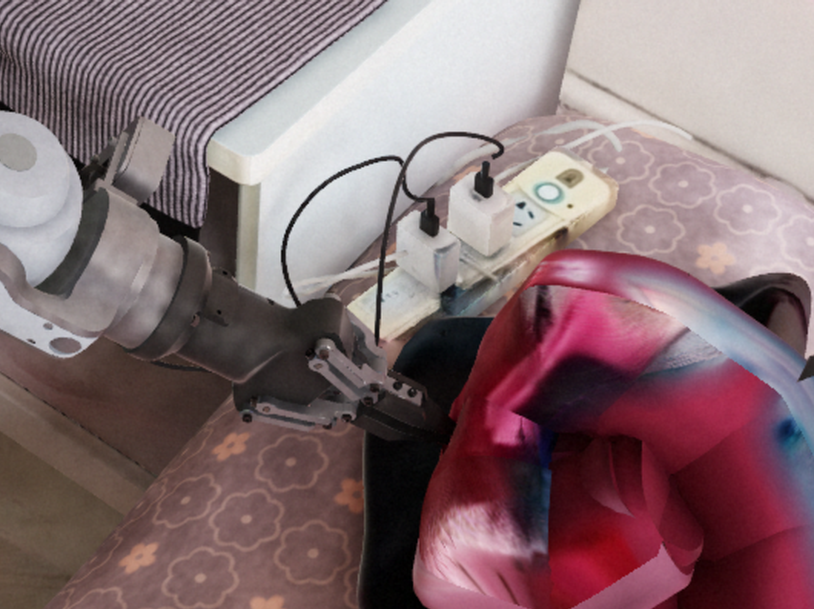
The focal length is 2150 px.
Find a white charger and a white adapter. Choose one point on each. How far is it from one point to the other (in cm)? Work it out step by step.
White charger: at (433, 261), depth ~ 138.1 cm
White adapter: at (475, 210), depth ~ 140.1 cm
Offset across the image ~ 4.3 cm
Depth offset = 140.1 - 138.1 = 2.0 cm
Straight-line distance = sqrt(offset across the image**2 + depth offset**2) = sqrt(4.3**2 + 2.0**2) = 4.7 cm
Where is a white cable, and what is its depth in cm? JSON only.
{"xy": [350, 272], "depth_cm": 136.0}
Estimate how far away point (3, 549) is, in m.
1.86
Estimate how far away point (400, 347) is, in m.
1.37
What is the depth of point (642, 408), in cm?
111.8
